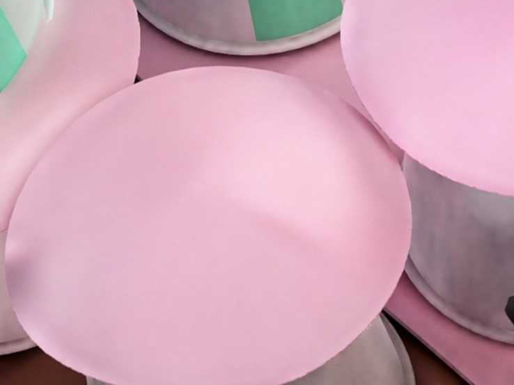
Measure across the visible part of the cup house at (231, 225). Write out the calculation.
Actual span ≈ 7.7 cm
Edges: (9, 225), (412, 225)
Span in the image = 412 − 9 = 403 px
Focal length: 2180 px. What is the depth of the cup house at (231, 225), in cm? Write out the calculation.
Depth = focal length × actual span ÷ span in the image = 2180 × 7.7 ÷ 403 = 41.7 cm
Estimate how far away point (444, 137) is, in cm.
41.3
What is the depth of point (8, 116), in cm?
42.3
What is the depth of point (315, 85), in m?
0.426
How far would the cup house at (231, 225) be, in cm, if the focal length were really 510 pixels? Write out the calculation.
Depth = focal length × actual span ÷ span in the image = 510 × 7.7 ÷ 403 = 9.7 cm
